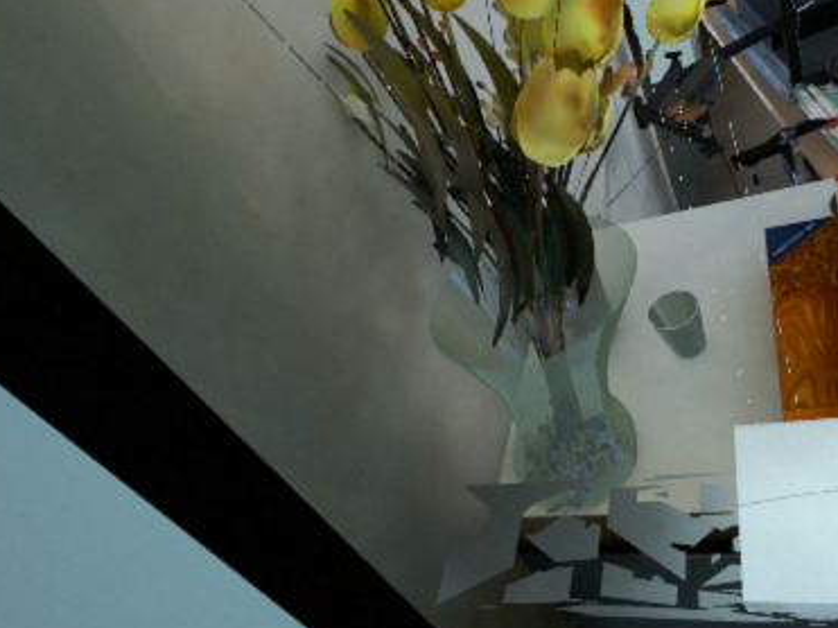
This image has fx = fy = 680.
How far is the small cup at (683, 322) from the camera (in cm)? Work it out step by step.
True size ≈ 7.1 cm
Endpoints: (661, 295), (704, 347)
Apparent size = √((704 − 661)² + (347 − 295)²) = 67 px
Distance from the camera = focal length × true size / apparent size = 680 × 7.1 / 67 = 72.1 cm
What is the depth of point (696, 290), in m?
0.811
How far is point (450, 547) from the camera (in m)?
0.617
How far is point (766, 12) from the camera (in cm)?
179.2
